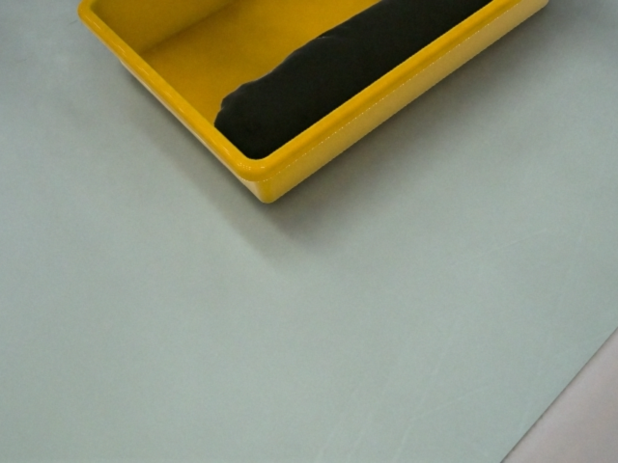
1. I'd like the distance from the camera to pixel (217, 143).
[A] 201mm [B] 401mm
B
2. Need the closer of pixel (97, 61) and pixel (17, 209) to the camera.
[A] pixel (17, 209) [B] pixel (97, 61)
A
3. Going by depth from the camera, is pixel (306, 259) the nearer one relative to pixel (605, 393)?
[A] No [B] Yes
A
4. Range to pixel (316, 302)?
[A] 408mm [B] 825mm
A
